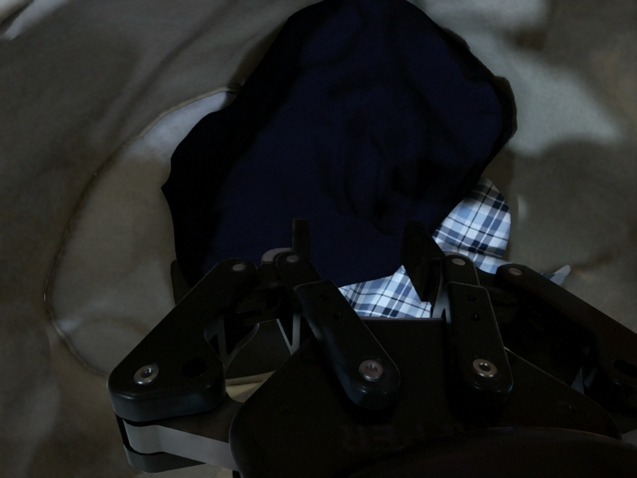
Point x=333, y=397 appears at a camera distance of 7.6 cm.
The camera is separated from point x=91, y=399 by 37.5 cm.
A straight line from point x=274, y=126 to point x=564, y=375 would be 23.6 cm long.
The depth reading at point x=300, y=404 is 7.4 cm.
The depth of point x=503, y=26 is 21.3 cm.
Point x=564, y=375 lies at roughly 10.8 cm from the camera.
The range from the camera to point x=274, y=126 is 27.3 cm.
